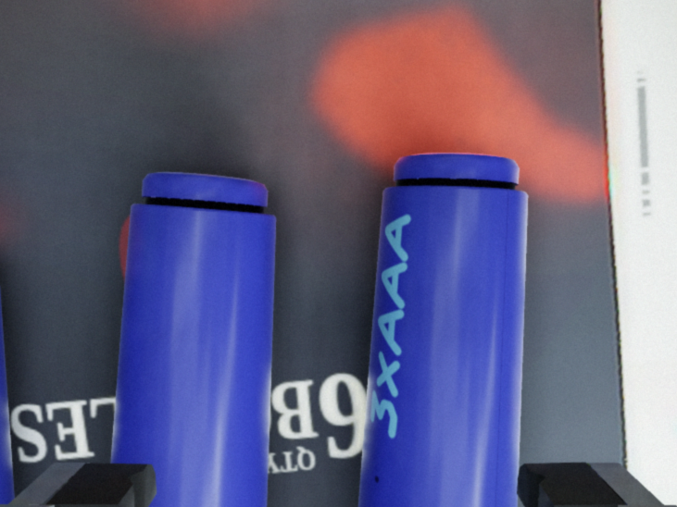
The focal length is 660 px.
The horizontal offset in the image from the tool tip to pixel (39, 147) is 7 centimeters to the left.
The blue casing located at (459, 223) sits 6 centimeters from the gripper's fingertips.
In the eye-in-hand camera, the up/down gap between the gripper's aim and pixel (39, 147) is 6 centimeters up.
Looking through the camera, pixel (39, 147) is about 17 centimeters away.
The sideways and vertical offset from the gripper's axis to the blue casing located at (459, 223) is 2 centimeters to the right and 4 centimeters up.
